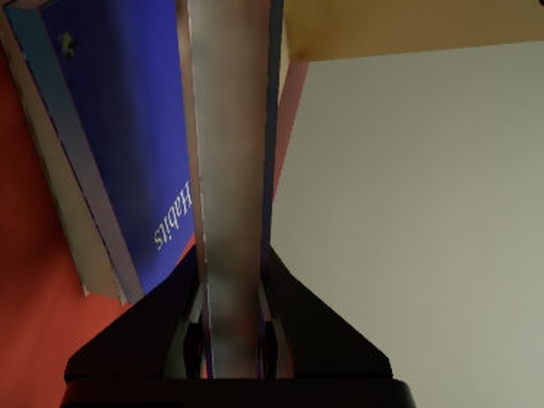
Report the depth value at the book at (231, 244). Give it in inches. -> approximately 4.8 inches
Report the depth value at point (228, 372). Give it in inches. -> approximately 6.2 inches
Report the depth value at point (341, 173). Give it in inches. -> approximately 64.2 inches
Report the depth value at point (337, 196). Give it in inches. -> approximately 62.9 inches
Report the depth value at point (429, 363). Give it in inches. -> approximately 53.4 inches
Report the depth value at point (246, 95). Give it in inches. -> approximately 3.8 inches
